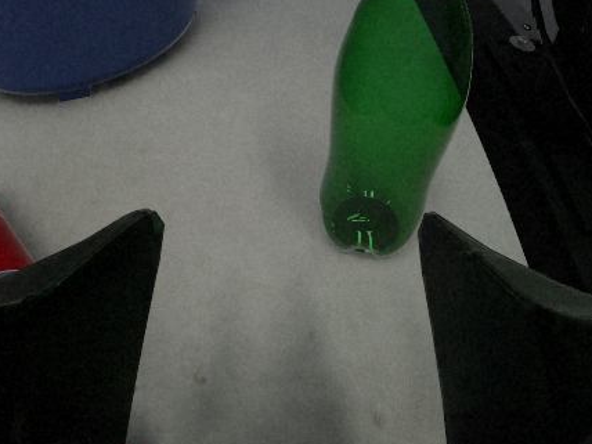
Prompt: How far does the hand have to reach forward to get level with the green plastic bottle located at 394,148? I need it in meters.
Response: 0.044 m

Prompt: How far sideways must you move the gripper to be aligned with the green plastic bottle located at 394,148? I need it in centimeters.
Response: 4.3 cm to the right

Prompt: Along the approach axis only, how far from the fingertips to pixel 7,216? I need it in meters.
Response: 0.061 m

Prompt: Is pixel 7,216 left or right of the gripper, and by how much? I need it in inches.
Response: 6.4 in to the left

